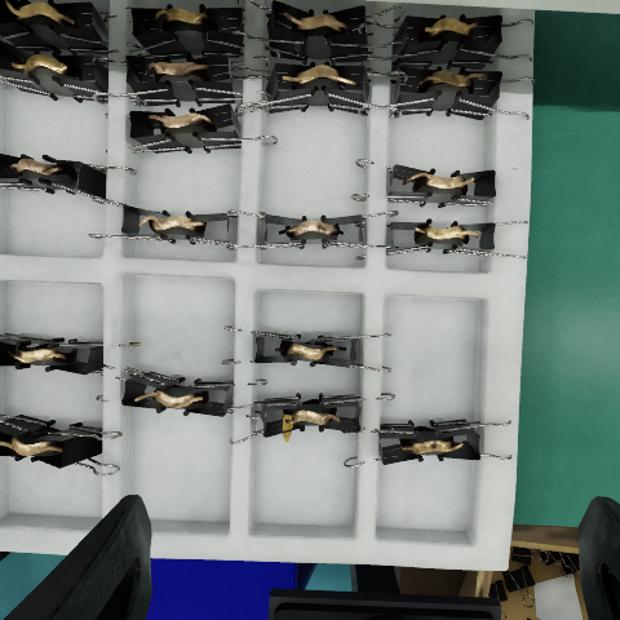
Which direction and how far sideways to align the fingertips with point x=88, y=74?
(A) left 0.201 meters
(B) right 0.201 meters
A
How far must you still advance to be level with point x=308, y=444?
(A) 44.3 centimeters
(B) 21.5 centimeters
B
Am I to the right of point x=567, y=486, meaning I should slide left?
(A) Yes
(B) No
B
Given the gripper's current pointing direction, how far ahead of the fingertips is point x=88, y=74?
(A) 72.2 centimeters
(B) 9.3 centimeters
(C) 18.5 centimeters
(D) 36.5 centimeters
D
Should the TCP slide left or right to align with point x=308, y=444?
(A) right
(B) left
B
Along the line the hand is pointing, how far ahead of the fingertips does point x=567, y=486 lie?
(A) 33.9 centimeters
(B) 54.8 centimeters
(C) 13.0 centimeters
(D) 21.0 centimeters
D
